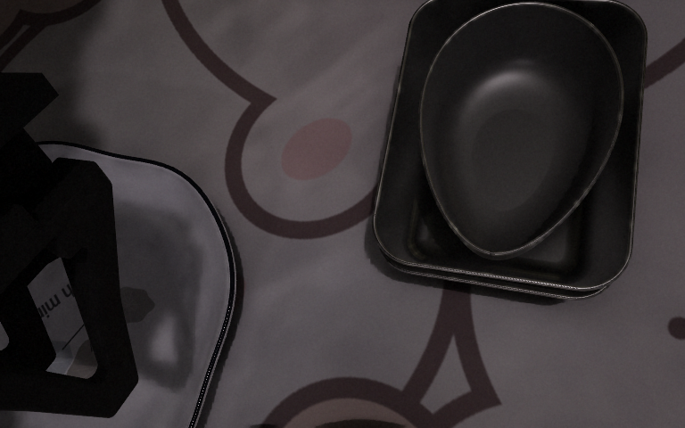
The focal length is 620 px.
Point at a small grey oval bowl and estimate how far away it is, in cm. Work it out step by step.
Location: (506, 178)
Edge pixels: (434, 200), (601, 33)
Size in the image = √((601 - 434)² + (200 - 33)²) = 236 px
Physical size ≈ 10.1 cm
Depth = focal length · physical size / size in the image = 620 · 10.1 / 236 = 26.5 cm
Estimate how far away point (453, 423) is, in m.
0.29
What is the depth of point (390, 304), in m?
0.31
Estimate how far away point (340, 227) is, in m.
0.33
